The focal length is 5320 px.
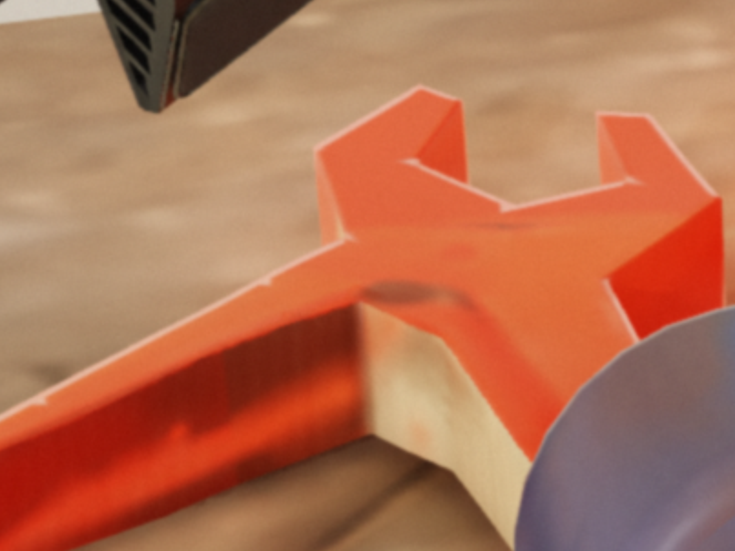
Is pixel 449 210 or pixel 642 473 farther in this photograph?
pixel 449 210

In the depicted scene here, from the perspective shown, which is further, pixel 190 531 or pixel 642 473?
pixel 190 531

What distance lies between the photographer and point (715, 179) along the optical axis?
2.355 ft

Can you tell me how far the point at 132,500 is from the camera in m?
0.642

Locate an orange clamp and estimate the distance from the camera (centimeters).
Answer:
(429, 334), 63.9 centimeters

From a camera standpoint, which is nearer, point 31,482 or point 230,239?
point 31,482

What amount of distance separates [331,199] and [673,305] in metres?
0.048

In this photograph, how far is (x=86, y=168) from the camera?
2.419 ft

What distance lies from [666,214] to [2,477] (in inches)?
3.59

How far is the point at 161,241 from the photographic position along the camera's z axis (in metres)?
0.714

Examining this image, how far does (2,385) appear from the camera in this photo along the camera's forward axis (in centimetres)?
68.0

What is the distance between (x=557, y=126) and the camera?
2.419 ft

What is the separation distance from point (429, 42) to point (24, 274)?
3.40 inches

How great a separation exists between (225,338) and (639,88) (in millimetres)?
122

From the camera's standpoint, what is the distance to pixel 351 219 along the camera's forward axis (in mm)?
670

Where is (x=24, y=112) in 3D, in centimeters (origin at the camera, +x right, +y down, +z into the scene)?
(-4.9, -2.3, 75.6)

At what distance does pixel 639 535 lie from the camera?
0.538 m

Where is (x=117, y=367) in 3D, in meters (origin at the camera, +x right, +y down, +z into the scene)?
(-0.030, 0.011, 0.643)
